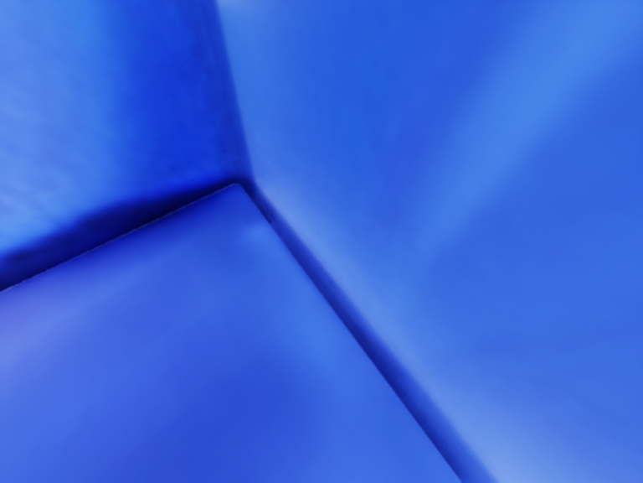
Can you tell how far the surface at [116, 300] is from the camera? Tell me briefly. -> It's about 6.0cm away.
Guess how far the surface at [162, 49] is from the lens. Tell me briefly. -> It's roughly 5.8cm from the lens.
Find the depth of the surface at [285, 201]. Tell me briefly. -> Depth: 7.2cm.
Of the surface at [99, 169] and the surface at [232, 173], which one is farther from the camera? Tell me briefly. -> Probably the surface at [232, 173].
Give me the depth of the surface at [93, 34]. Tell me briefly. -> Depth: 5.0cm.
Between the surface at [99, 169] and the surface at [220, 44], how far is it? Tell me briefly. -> The distance is about 5.2cm.
